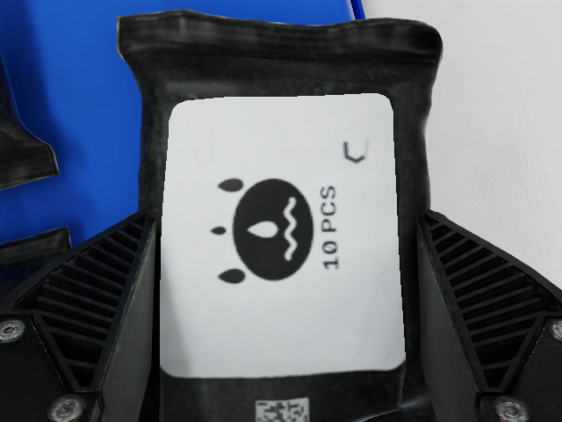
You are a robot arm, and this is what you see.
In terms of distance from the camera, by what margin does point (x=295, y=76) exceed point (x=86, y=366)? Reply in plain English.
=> That's about 4.6 centimeters.
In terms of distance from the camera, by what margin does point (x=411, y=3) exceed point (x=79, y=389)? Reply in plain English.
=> That's about 20.5 centimeters.
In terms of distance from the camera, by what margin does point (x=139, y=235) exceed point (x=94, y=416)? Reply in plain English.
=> That's about 4.6 centimeters.
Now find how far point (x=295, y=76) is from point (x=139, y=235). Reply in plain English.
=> Around 5.2 centimeters, point to point.
